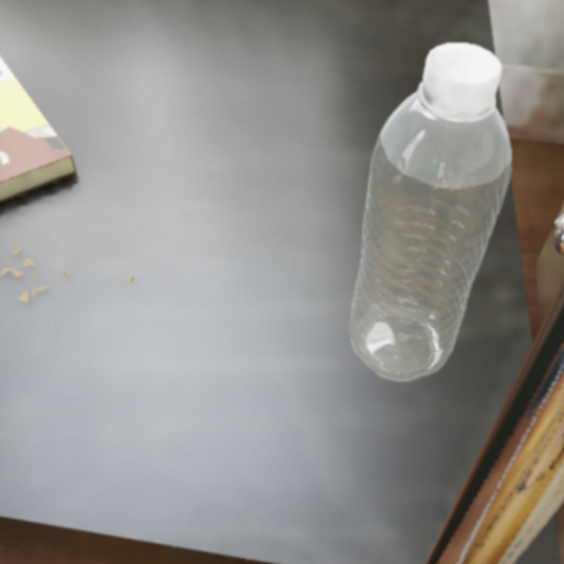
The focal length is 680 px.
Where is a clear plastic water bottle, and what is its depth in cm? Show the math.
Location: (430, 248)
Opposite edges: (362, 228), (485, 251)
Apparent size = sqrt((485 - 362)**2 + (251 - 228)**2) = 125 px
Real size ~ 5.9 cm
Distance = focal length * real size / apparent size = 680 * 5.9 / 125 = 32.1 cm
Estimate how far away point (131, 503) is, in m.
0.339
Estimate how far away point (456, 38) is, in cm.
65.1
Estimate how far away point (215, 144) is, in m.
0.528
